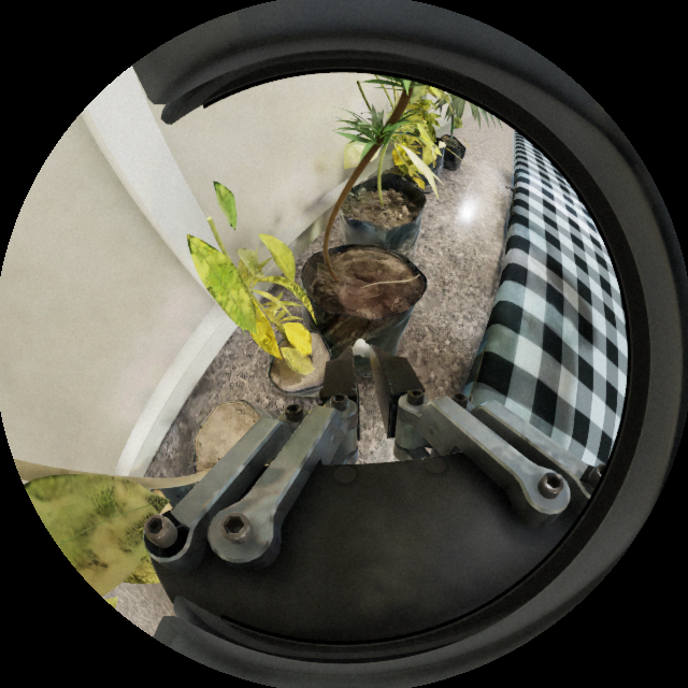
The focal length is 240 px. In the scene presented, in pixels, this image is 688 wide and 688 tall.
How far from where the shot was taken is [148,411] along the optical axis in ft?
0.906

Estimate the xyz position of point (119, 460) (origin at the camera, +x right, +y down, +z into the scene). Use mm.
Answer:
(-373, 194, 243)

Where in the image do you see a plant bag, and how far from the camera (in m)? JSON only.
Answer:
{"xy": [348, 301], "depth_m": 0.257}

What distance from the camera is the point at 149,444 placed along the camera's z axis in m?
0.272

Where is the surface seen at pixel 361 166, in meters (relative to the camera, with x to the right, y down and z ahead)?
(0.011, -0.111, 0.122)

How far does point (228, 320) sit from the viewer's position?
13.38 inches

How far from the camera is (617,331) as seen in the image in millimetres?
282

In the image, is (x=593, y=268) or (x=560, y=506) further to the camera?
(x=593, y=268)

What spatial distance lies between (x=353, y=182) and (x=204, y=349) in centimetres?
30.5

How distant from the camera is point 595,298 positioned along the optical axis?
0.317 meters

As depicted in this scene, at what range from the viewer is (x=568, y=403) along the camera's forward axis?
0.813ft

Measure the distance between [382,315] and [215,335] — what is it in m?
0.248

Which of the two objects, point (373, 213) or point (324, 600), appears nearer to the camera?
point (324, 600)

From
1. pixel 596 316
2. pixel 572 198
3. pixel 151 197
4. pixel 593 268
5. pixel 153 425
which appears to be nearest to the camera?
pixel 151 197

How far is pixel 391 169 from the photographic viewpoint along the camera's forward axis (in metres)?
0.383

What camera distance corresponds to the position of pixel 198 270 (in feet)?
0.279

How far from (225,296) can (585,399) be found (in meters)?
0.484

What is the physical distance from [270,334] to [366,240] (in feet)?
0.761
